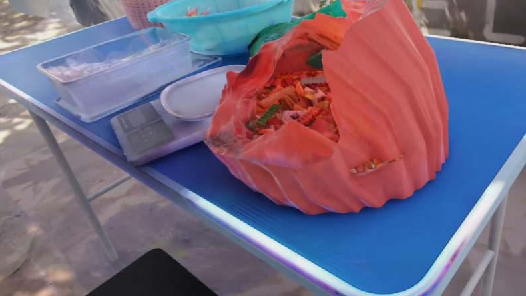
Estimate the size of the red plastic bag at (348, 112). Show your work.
Actual size: about 24.5 cm
Endpoints: (239, 178), (436, 60)
Size in the image = sqrt((436 - 239)^2 + (178 - 60)^2) = 230 px
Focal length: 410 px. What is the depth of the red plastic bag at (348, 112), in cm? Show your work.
Depth = focal length * actual size / size in the image = 410 * 24.5 / 230 = 43.7 cm
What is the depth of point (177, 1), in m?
0.950
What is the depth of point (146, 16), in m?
1.040
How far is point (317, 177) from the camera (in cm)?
39.2
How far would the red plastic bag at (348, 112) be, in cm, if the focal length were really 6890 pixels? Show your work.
Depth = focal length * actual size / size in the image = 6890 * 24.5 / 230 = 733.9 cm
